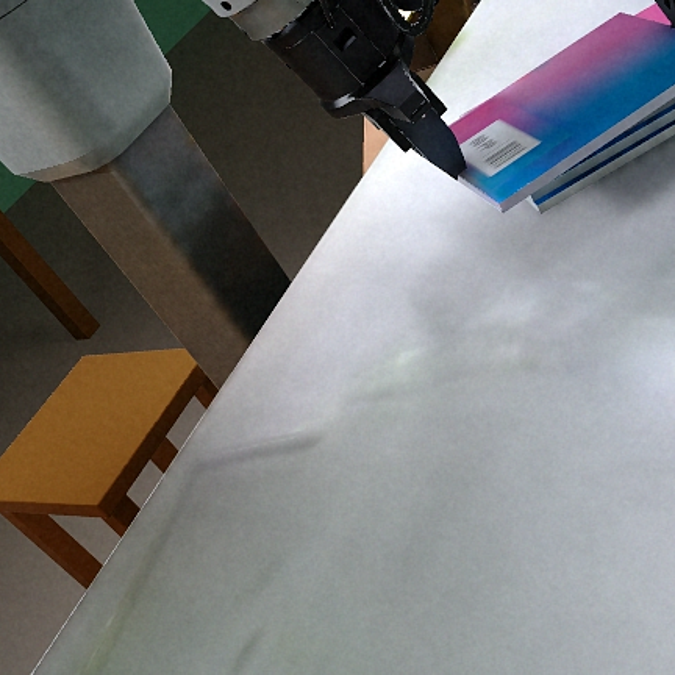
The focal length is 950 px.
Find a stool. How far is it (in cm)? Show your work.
Pixel: (108, 416)
Edge pixels: (29, 540), (172, 348)
Size in pixels = √((172 − 29)² + (540 − 348)²) = 239 px
Physical size ≈ 36.6 cm
Depth = focal length × physical size / size in pixels = 950 × 36.6 / 239 = 145.5 cm
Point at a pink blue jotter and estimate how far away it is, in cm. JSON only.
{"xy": [553, 100], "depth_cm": 68.7}
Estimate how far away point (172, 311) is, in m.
0.95
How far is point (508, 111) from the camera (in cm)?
70.5
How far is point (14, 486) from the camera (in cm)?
138.7
